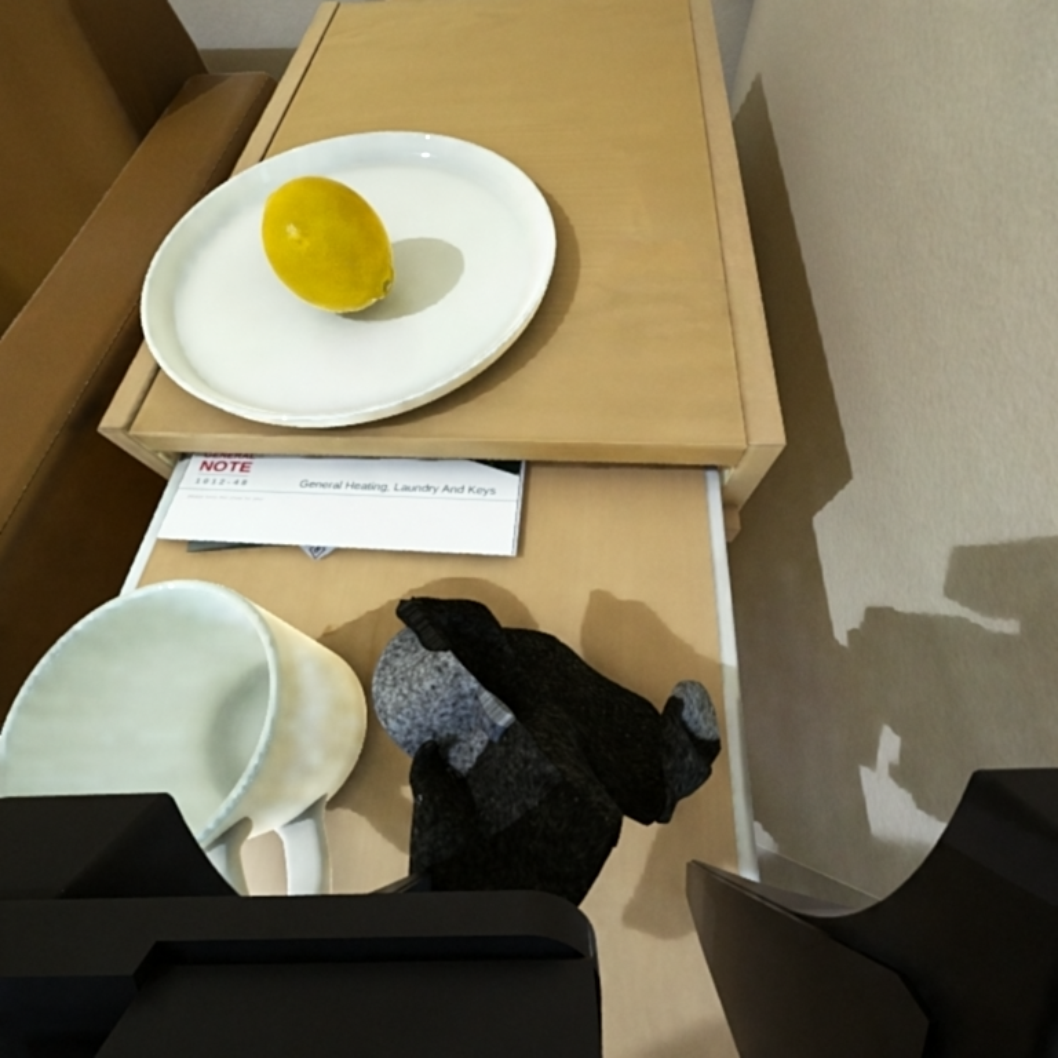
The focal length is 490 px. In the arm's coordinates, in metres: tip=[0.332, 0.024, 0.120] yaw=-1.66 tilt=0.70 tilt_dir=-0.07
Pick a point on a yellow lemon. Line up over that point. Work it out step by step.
Yellow lemon: pixel (323, 265)
Going straight down, the gripper lands at: (564, 832)
Error right in the image ≈ -0.113 m
Error up in the image ≈ 0.270 m
Image right, in the arm's axes = (cos(yaw), sin(yaw)) = (cos(-1.66), sin(-1.66)) = (-0.089, -0.996)
Image up, in the arm's axes = (-sin(yaw), cos(yaw)) = (0.996, -0.089)
Move = error right × image right + error up × image up = -0.113 × (-0.089, -0.996) + 0.270 × (0.996, -0.089) = (0.279, 0.089) m
Goal = tip + move = (0.332, 0.024) + (0.279, 0.089) = (0.611, 0.113) m
Length of the move = √(0.279² + 0.089²) = 0.293 m
Lined up before moving (within 0.02 m)? 0.293 ≥ 0.02, so no
